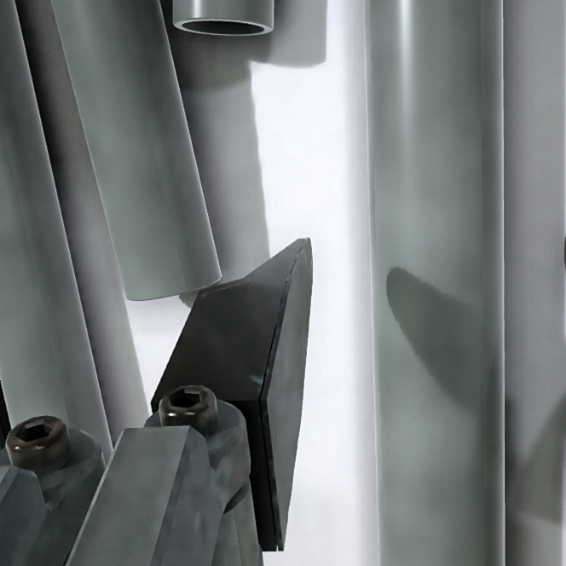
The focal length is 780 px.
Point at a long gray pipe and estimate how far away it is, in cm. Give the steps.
Position in the image: (455, 489)
Opposite edges: (370, 286), (503, 286)
Size in the image = 503 - 370 = 133 px
Real size ≈ 2.6 cm
Distance = focal length · real size / size in the image = 780 · 2.6 / 133 = 15.2 cm
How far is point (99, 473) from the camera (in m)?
0.070
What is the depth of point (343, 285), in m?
0.178
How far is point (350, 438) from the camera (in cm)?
18.2
